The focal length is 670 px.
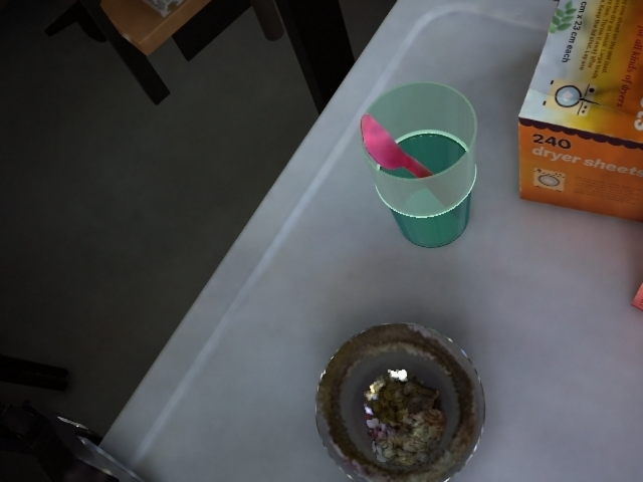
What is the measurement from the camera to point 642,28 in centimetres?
49.0

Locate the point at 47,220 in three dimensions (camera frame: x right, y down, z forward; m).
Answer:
(-0.770, -0.058, 1.893)

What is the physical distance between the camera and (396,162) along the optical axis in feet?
1.721

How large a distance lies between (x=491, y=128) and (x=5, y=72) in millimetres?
2023

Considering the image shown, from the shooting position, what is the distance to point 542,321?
0.547m

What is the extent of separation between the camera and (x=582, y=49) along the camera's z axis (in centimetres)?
49.8

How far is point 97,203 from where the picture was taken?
6.163 feet

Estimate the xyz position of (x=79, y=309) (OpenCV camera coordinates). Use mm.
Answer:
(-624, 178, 1738)

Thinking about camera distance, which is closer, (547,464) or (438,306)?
(547,464)

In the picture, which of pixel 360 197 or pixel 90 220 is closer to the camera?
pixel 360 197

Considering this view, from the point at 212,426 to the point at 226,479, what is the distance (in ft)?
0.151

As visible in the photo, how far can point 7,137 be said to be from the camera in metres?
2.073

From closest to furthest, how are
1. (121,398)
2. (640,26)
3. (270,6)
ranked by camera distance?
(640,26) → (270,6) → (121,398)

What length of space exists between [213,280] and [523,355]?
0.283m

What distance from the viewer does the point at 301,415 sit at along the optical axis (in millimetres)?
559

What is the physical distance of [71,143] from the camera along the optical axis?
6.565 feet

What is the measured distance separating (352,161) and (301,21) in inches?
23.22
